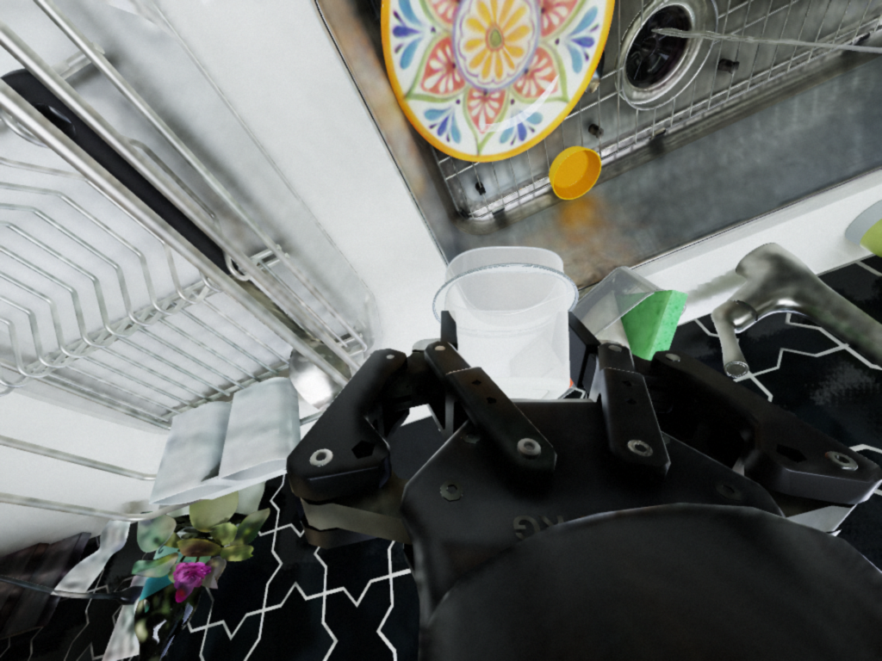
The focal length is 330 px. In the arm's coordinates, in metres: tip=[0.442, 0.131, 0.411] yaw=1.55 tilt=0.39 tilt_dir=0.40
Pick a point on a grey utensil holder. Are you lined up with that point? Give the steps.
Grey utensil holder: at (209, 459)
Going straight down, the gripper lands at: (419, 121)
Error right in the picture ≈ -0.260 m
Error up in the picture ≈ -0.213 m
Picture right, in the arm's axes = (cos(yaw), sin(yaw)) = (cos(1.55), sin(1.55)) = (0.021, 1.000)
Picture up, in the arm's axes = (-sin(yaw), cos(yaw)) = (-1.000, 0.021)
Move = error right × picture right + error up × picture up = -0.260 × (0.021, 1.000) + (-0.213) × (-1.000, 0.021) = (0.208, -0.264) m
Target = tip + move = (0.442, 0.131) + (0.208, -0.264) = (0.650, -0.133) m
Distance to move = √(0.208² + (-0.264)²) = 0.336 m
Lined up (within 0.02 m)? 0.336 ≥ 0.02, so no
